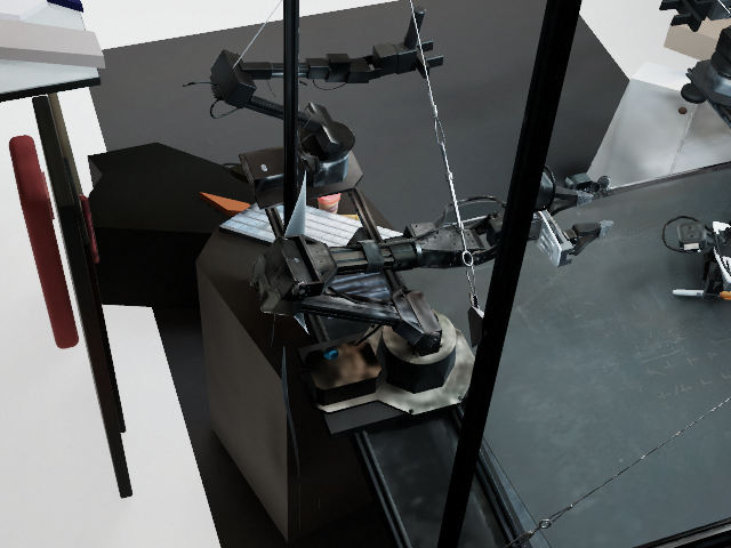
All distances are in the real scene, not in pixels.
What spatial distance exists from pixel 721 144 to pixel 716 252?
3.130ft

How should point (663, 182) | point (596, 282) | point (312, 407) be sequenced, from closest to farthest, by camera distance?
point (312, 407), point (596, 282), point (663, 182)

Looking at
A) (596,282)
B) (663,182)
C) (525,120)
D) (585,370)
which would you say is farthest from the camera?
(663,182)

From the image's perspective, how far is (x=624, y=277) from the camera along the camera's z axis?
7.144 feet

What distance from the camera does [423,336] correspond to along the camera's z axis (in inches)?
72.07

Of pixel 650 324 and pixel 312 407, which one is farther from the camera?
pixel 650 324

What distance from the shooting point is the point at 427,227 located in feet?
5.804

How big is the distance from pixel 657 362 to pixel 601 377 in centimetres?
11.2

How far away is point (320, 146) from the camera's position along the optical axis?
2224 millimetres

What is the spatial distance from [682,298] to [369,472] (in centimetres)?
71.4

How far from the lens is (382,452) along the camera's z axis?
1.896 m

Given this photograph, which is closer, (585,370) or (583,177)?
(585,370)

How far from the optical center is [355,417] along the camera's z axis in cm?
189.4

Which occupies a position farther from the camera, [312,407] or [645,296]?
[645,296]

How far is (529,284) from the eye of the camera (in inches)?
84.83

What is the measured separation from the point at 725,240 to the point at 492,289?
1.018 metres

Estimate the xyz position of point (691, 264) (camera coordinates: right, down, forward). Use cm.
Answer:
(62.7, -1.9, 220.9)

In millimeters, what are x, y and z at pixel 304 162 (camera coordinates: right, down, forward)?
(-116, -212, 2191)

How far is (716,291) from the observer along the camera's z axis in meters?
2.112

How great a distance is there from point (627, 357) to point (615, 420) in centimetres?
14.2

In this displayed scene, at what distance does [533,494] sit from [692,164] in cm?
143.2

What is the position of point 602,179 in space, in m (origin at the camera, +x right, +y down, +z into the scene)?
(0.476, -0.189, 2.310)

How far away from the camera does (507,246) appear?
108.8 centimetres
